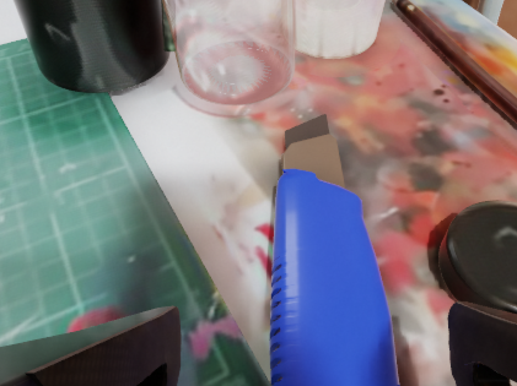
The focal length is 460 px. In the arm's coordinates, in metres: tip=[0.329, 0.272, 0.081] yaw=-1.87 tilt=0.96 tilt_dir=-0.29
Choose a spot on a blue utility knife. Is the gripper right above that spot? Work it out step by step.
Blue utility knife: at (322, 362)
Going straight down, the gripper lands at: (311, 351)
Offset right in the picture ≈ 0.003 m
Offset up in the picture ≈ -0.002 m
Picture right, in the arm's axes = (cos(yaw), sin(yaw)) = (cos(-1.87), sin(-1.87)) = (-0.295, -0.956)
Picture up, in the arm's axes = (-sin(yaw), cos(yaw)) = (0.956, -0.295)
Move = offset right × picture right + offset up × picture up = 0.003 × (-0.295, -0.956) + (-0.002) × (0.956, -0.295) = (-0.003, -0.002) m
New position = tip + move = (0.329, 0.272) + (-0.003, -0.002) = (0.326, 0.270) m
Distance to move = √((-0.003)² + (-0.002)²) = 0.004 m
Lined up (within 0.02 m)? 0.004 < 0.02, so yes
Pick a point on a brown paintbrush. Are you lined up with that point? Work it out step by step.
Brown paintbrush: at (453, 54)
Going straight down, the gripper lands at: (311, 351)
Offset right in the picture ≈ 0.075 m
Offset up in the picture ≈ 0.144 m
Picture right, in the arm's axes = (cos(yaw), sin(yaw)) = (cos(-1.87), sin(-1.87)) = (-0.295, -0.956)
Picture up, in the arm's axes = (-sin(yaw), cos(yaw)) = (0.956, -0.295)
Move = offset right × picture right + offset up × picture up = 0.075 × (-0.295, -0.956) + 0.144 × (0.956, -0.295) = (0.116, -0.114) m
New position = tip + move = (0.329, 0.272) + (0.116, -0.114) = (0.445, 0.158) m
Distance to move = √(0.116² + (-0.114)²) = 0.163 m
Lined up (within 0.02 m)? 0.163 ≥ 0.02, so no
